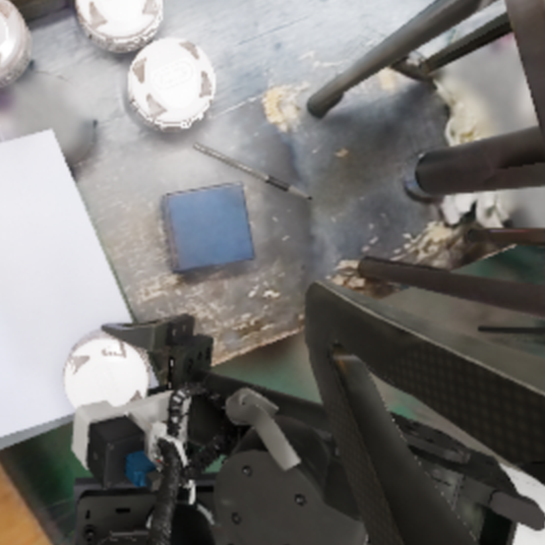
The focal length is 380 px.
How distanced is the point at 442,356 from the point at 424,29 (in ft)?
0.87

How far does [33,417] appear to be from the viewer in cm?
33.9

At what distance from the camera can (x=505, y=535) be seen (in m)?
0.27

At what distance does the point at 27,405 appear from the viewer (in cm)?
33.5

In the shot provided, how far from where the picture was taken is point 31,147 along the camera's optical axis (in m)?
0.30

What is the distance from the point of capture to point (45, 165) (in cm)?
31.0

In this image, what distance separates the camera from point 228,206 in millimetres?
347

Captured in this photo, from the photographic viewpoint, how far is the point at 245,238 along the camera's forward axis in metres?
0.36

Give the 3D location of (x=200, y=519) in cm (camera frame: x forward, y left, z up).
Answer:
(37.4, 8.2, -22.4)

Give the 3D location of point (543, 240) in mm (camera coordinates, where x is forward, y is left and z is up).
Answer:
(417, -200, 36)

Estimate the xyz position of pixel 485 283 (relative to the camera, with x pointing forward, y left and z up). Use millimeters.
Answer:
(320, -122, -1)

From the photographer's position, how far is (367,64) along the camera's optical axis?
1.033ft

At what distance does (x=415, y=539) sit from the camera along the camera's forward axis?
7.8cm
